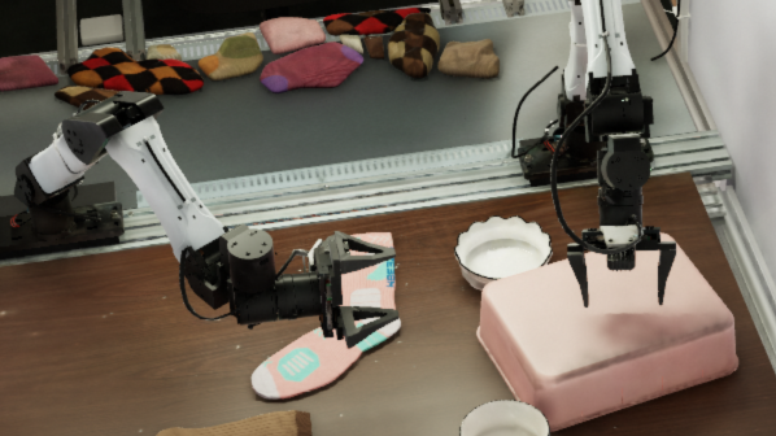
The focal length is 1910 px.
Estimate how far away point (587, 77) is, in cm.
248.3
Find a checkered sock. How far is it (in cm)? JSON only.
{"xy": [179, 74], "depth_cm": 308.8}
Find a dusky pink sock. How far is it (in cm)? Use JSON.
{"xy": [31, 72], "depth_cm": 311.2}
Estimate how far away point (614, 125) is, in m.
2.465
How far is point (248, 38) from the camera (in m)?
3.163
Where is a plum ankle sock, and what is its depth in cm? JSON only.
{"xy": [318, 72], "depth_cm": 309.9}
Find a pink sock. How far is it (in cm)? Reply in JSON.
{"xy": [297, 38], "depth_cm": 316.1}
